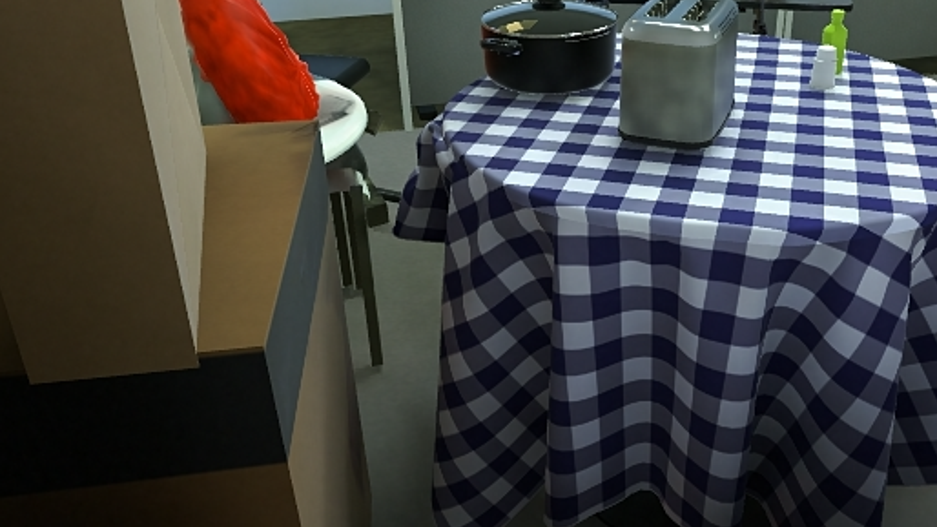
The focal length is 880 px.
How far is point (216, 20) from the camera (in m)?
1.761
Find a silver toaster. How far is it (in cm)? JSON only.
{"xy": [677, 77], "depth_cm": 126.4}
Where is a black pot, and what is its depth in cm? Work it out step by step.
Pixel: (536, 62)
Opposite edges: (485, 59), (616, 59)
Apparent size = 616 − 485 = 131 px
Physical size ≈ 23.1 cm
Distance = focal length × physical size ÷ apparent size = 880 × 23.1 ÷ 131 = 155.2 cm
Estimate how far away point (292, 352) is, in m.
1.009
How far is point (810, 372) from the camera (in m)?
1.214
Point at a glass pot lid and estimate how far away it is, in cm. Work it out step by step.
Pixel: (527, 15)
Opposite edges: (481, 15), (617, 15)
Apparent size = 617 − 481 = 136 px
Physical size ≈ 24.3 cm
Distance = focal length × physical size ÷ apparent size = 880 × 24.3 ÷ 136 = 157.2 cm
